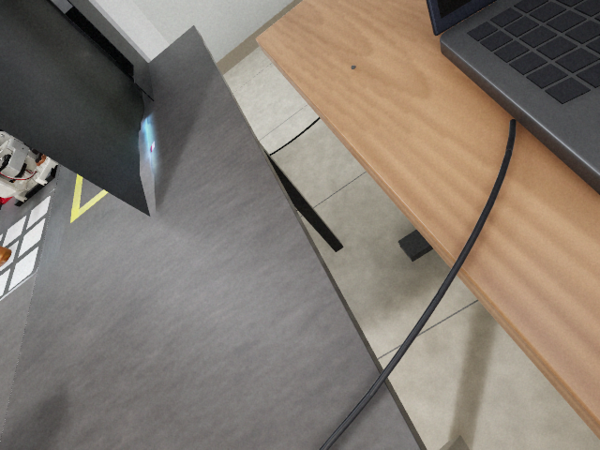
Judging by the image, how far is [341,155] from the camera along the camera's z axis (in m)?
1.307

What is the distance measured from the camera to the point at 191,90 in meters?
0.497

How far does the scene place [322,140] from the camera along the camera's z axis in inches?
55.41

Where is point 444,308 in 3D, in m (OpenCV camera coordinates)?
(0.402, 0.233, 0.855)

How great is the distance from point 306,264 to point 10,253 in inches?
21.77

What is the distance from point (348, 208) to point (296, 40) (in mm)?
790

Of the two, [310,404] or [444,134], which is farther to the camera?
[444,134]

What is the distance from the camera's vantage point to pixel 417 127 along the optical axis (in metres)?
0.255

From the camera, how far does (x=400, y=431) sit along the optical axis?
0.165 m

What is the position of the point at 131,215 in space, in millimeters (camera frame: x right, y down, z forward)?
(-217, -13, 397)

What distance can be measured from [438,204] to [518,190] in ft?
0.155

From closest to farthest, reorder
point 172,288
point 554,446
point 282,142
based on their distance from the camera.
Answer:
point 172,288
point 554,446
point 282,142

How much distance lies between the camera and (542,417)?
66.9 centimetres

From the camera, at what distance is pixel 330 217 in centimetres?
118.1

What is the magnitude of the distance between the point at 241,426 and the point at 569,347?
0.635 ft

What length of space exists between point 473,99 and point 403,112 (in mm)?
54

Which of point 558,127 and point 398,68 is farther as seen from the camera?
point 398,68

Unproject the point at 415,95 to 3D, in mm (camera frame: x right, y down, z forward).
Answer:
(103, -115, 273)

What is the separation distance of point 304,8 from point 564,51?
14.12 inches

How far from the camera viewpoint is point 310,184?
130.9 cm

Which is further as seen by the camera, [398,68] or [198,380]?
[398,68]

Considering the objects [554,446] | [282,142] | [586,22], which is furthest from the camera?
[282,142]

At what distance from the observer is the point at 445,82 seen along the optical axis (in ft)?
0.867
